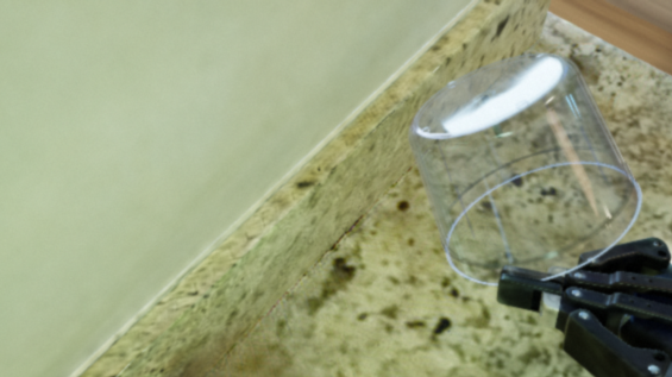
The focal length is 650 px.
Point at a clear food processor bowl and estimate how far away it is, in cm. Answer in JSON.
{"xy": [496, 192], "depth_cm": 38.5}
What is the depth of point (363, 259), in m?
0.528
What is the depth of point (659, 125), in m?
0.565
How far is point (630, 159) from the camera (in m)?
0.551
